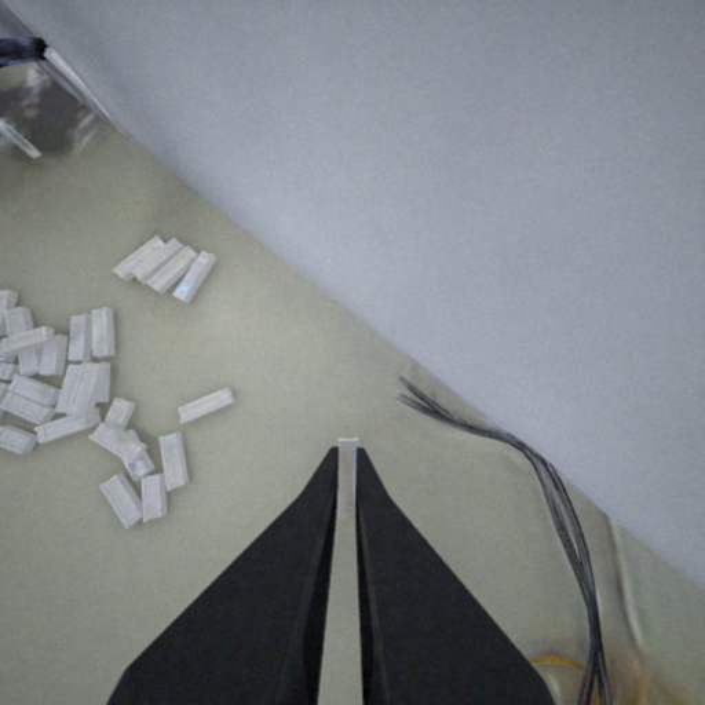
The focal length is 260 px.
the point at [44, 336]-the point at [295, 601] closer to camera: The point at [295, 601]
measured depth of the pale rectangular block at [143, 254]: 150 mm
depth of the point at [552, 514]: 132 mm
viewer distance to the point at [241, 585]: 43 mm
nearest to cam (the point at [175, 460]|the point at [368, 685]): The point at [368, 685]
camera range to the point at [41, 415]: 130 mm
